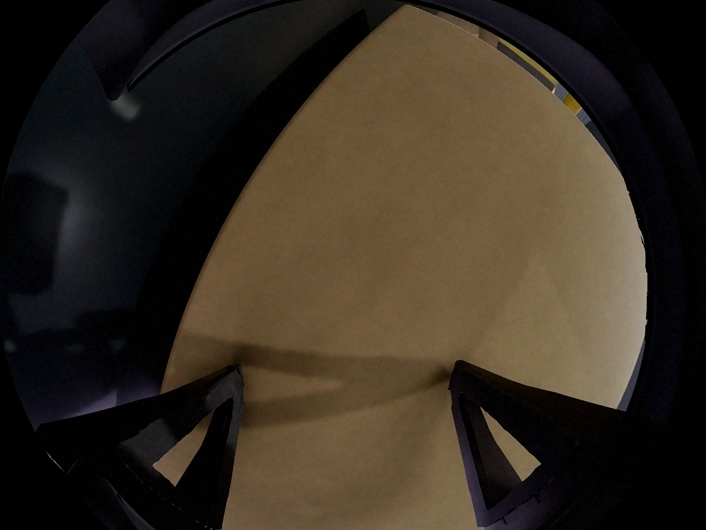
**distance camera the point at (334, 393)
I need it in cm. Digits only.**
9.1

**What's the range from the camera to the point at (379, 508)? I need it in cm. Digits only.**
9.1

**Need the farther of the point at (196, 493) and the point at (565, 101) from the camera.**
point at (565, 101)

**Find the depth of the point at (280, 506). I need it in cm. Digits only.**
8.8

